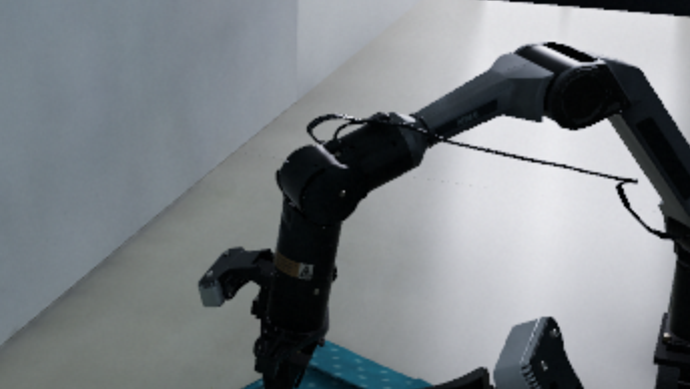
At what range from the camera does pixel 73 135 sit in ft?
4.737

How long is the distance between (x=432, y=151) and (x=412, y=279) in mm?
494

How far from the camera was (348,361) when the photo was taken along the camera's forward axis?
52.29 inches

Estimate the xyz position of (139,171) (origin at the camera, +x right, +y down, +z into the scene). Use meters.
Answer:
(-0.285, -0.032, 1.644)

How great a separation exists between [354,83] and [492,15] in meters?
0.695

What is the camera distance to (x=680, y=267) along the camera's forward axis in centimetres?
132.3

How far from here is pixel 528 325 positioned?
77.9 centimetres

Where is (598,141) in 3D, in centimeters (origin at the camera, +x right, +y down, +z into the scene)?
(43.0, -9.2, 208.7)

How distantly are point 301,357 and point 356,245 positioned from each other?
1.707 feet

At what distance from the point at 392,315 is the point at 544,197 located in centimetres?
46.9

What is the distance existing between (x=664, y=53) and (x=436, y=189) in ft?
3.290

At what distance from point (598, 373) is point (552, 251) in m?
0.322

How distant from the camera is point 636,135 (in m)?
1.201

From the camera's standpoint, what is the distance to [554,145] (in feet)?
6.763

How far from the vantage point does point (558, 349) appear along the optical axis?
77.6 cm

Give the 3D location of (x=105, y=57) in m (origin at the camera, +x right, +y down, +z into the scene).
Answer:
(-0.303, -0.174, 1.493)

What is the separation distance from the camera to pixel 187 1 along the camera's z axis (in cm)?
171.0

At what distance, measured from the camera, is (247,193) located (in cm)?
181.4
